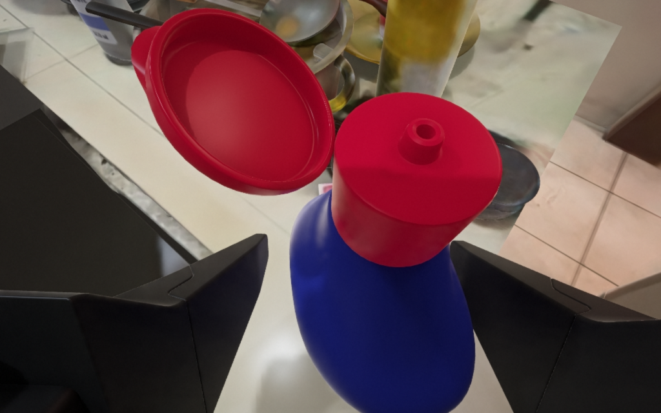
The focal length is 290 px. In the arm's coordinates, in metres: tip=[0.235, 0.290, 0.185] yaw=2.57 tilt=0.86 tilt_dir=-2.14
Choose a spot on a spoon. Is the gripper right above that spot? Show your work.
Spoon: at (146, 24)
Going straight down, the gripper lands at: (339, 314)
Offset right in the image ≈ -0.202 m
Offset up in the image ≈ 0.251 m
Image right, in the arm's axes = (cos(yaw), sin(yaw)) = (cos(2.57), sin(2.57)) = (-0.841, 0.541)
Image up, in the arm's axes = (-sin(yaw), cos(yaw)) = (-0.541, -0.841)
Move = offset right × image right + offset up × image up = -0.202 × (-0.841, 0.541) + 0.251 × (-0.541, -0.841) = (0.034, -0.320) m
Goal = tip + move = (0.235, 0.290) + (0.034, -0.320) = (0.269, -0.030) m
Distance to move = √(0.034² + (-0.320)²) = 0.322 m
Lined up (within 0.02 m)? 0.322 ≥ 0.02, so no
